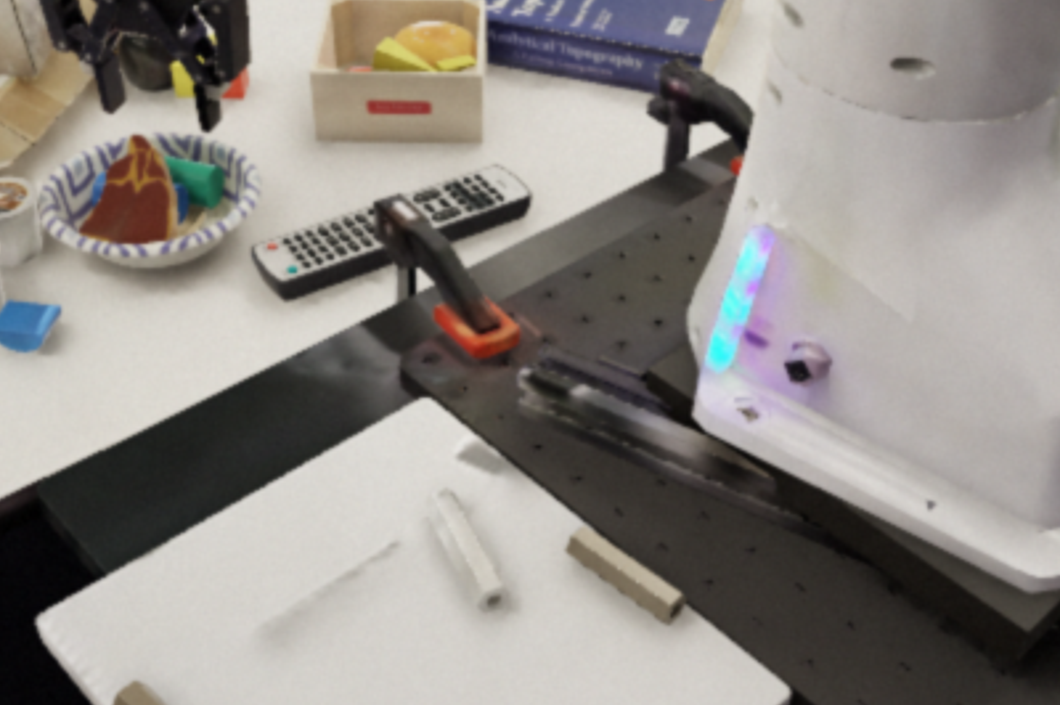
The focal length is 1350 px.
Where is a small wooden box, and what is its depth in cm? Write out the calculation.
Location: (459, 115)
Opposite edges: (310, 68), (484, 68)
Size in the image = 484 - 310 = 174 px
Real size ≈ 13.3 cm
Distance = focal length · real size / size in the image = 1350 · 13.3 / 174 = 103.2 cm
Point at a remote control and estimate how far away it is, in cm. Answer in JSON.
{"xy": [292, 253], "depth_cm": 91.7}
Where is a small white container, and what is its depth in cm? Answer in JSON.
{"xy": [17, 216], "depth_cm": 90.3}
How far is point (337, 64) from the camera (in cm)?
114.7
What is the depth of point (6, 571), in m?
1.68
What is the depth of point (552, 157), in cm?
106.2
